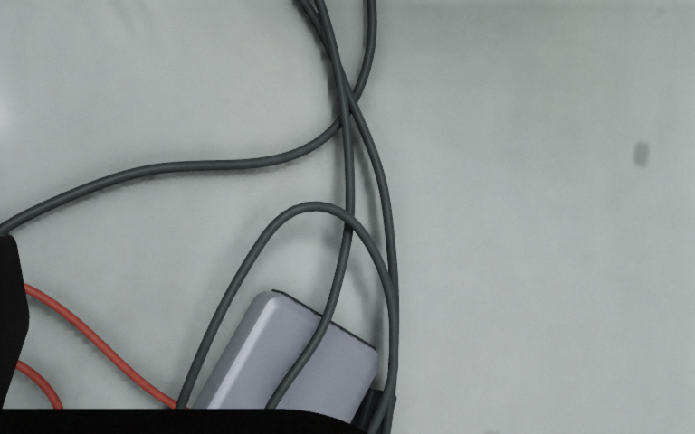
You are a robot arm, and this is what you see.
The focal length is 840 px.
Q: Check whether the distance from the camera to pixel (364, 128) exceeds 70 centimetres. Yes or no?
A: No
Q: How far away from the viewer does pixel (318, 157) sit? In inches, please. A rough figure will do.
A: ~15 inches
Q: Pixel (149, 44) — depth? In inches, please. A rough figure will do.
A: ~14 inches
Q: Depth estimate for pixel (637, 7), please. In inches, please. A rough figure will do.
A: ~18 inches
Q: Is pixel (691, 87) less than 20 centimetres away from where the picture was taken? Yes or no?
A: No
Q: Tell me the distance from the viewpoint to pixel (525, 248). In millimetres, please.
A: ~425 millimetres
